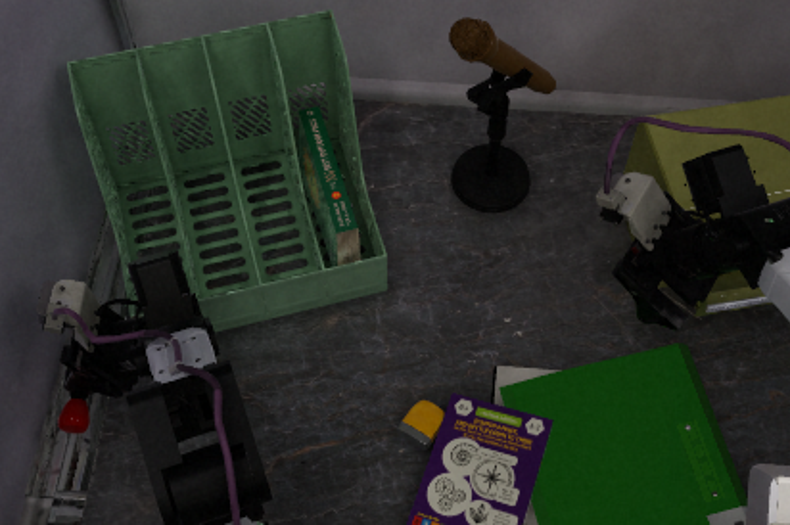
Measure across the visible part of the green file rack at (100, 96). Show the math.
Actual span ≈ 36.6 cm
Edge pixels: (201, 36), (259, 321)
Span in the image = √((259 − 201)² + (321 − 36)²) = 291 px
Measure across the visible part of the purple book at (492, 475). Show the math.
Actual span ≈ 13.1 cm
Edge pixels: (429, 457), (534, 488)
Span in the image = √((534 − 429)² + (488 − 457)²) = 109 px
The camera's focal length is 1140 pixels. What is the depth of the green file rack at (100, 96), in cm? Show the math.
Depth = focal length × actual span / span in the image = 1140 × 36.6 / 291 = 143.4 cm
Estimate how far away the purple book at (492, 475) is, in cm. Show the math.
Depth = focal length × actual span / span in the image = 1140 × 13.1 / 109 = 137.0 cm
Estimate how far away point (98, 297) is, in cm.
155.6
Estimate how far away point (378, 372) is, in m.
1.46
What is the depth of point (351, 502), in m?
1.37
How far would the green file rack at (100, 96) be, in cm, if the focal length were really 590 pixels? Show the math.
Depth = focal length × actual span / span in the image = 590 × 36.6 / 291 = 74.2 cm
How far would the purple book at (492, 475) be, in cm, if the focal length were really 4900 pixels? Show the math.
Depth = focal length × actual span / span in the image = 4900 × 13.1 / 109 = 588.9 cm
